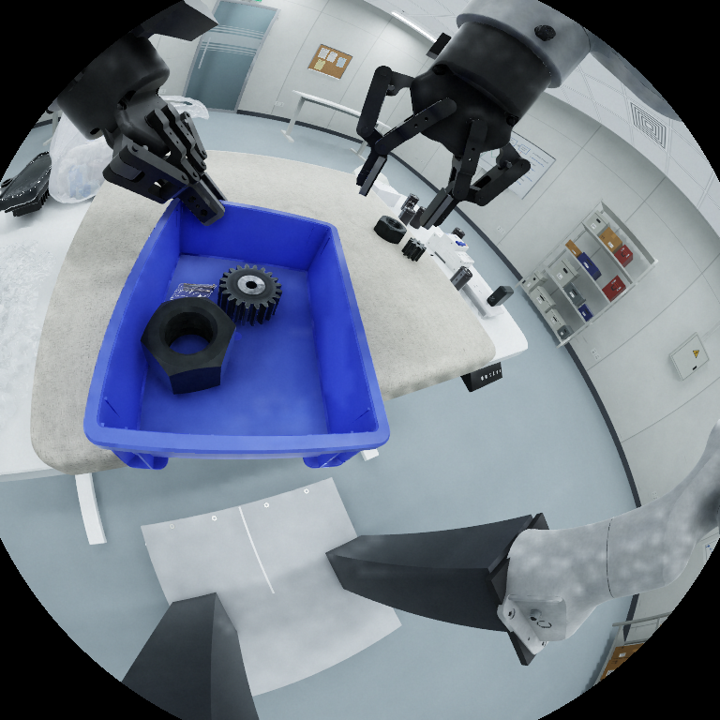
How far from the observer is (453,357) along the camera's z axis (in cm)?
30.5

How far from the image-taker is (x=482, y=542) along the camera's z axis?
0.344 meters

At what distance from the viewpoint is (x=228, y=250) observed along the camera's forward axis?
219 mm

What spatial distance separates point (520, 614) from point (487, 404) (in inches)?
57.91

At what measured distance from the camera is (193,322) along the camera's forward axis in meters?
0.160

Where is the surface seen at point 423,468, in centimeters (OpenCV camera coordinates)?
(27.5, 47.0, 111.7)

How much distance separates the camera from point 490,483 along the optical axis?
4.056 ft

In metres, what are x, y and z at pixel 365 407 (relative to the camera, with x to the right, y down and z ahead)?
(0.003, 0.026, 0.151)

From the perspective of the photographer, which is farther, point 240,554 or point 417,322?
point 240,554

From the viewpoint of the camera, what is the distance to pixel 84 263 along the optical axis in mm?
151

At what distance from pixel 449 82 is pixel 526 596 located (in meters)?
0.505

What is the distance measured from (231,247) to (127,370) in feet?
0.496

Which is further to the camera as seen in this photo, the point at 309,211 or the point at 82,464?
the point at 309,211

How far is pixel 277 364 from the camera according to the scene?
195 millimetres

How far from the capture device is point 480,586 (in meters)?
0.264

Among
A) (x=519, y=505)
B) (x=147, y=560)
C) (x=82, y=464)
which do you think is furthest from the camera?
(x=519, y=505)

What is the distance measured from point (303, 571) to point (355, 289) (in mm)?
810
